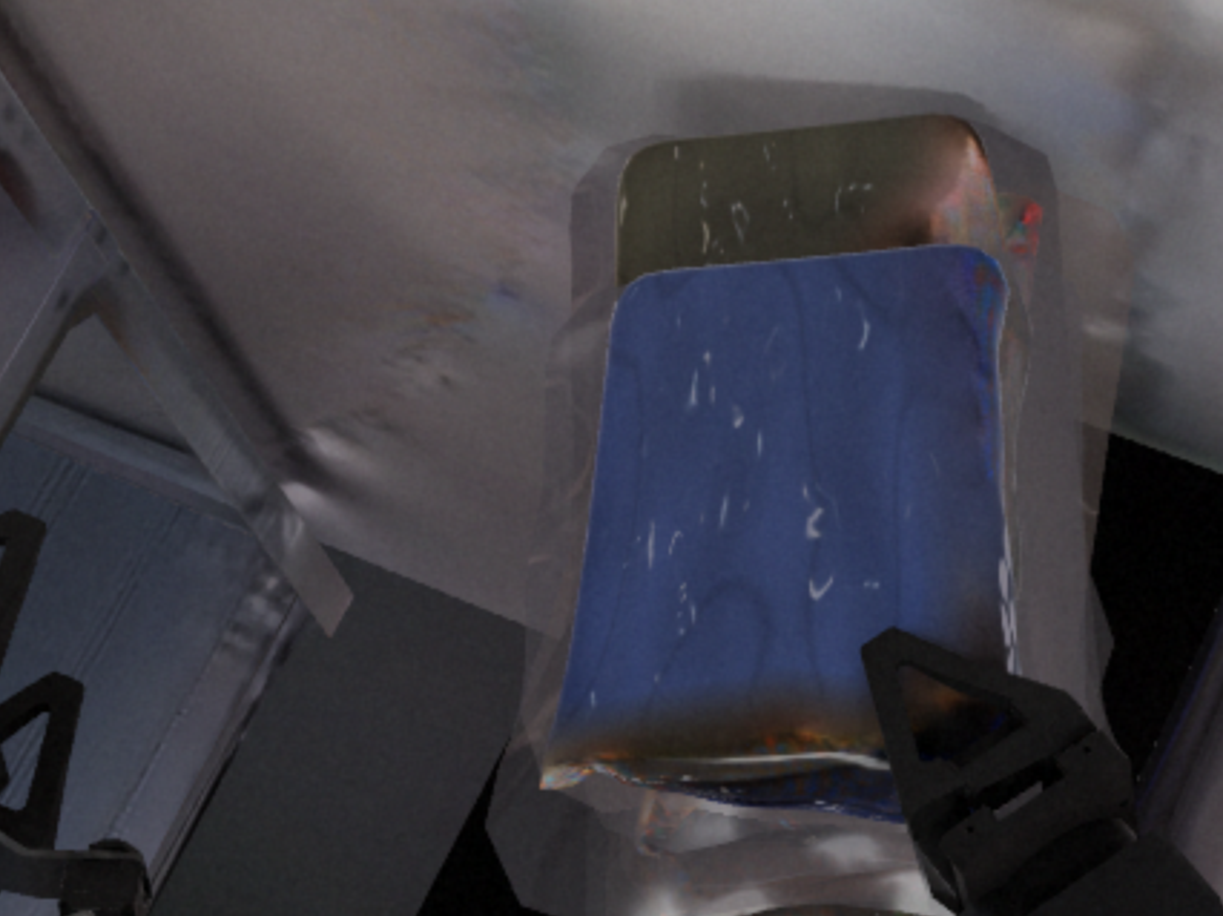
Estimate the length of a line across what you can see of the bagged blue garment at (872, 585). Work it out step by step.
Actual size ≈ 20.3 cm
Endpoints: (526, 593), (1085, 581)
Apparent size = √((1085 - 526)² + (593 - 581)²) = 559 px
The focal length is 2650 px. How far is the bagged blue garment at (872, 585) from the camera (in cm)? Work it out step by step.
Depth = focal length × actual size / apparent size = 2650 × 20.3 / 559 = 96.2 cm
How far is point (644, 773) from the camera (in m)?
0.898
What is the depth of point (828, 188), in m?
1.064
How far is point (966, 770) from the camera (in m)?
0.847
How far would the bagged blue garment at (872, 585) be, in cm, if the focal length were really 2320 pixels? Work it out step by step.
Depth = focal length × actual size / apparent size = 2320 × 20.3 / 559 = 84.3 cm
